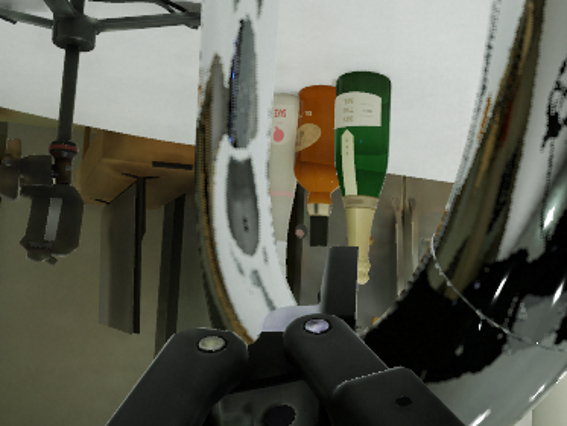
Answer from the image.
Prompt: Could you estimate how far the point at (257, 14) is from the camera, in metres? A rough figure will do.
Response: Estimated at 0.29 m.

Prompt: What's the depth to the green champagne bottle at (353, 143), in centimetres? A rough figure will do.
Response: About 98 cm.

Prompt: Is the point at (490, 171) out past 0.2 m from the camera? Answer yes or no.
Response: no

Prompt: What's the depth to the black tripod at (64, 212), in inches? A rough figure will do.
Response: 29 in, roughly.

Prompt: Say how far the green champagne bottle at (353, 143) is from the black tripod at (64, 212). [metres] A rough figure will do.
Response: Best guess: 0.42 m.

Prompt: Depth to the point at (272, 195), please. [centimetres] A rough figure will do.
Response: Close to 111 cm.

